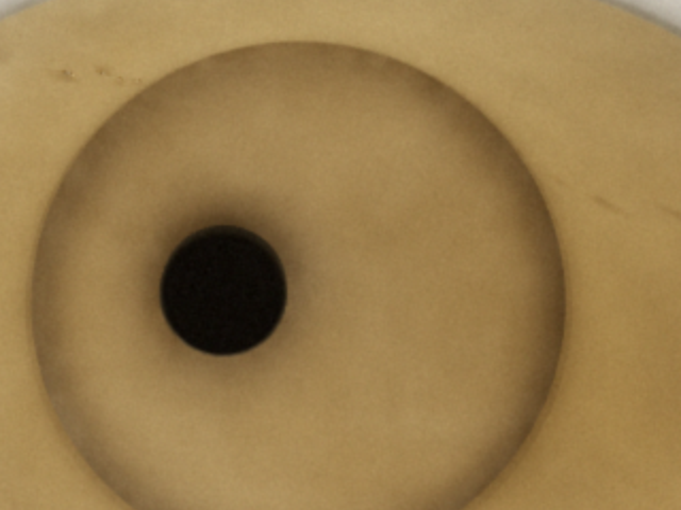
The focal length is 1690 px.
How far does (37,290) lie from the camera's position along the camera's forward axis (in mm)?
176

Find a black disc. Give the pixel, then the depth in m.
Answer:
[201,285], 0.171 m

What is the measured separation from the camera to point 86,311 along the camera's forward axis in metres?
0.18

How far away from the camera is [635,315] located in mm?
154

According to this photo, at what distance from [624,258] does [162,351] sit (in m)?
0.05

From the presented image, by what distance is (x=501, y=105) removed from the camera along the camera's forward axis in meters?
0.16

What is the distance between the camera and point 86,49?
11.4 cm

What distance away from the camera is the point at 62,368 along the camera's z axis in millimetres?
179

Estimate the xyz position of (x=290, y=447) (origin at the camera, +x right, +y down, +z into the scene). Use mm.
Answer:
(-5, 21, 181)

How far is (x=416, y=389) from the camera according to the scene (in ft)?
0.59

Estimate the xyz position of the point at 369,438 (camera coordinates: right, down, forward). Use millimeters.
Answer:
(3, 20, 181)

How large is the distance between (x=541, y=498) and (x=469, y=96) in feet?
0.13

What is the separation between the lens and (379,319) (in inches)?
7.04
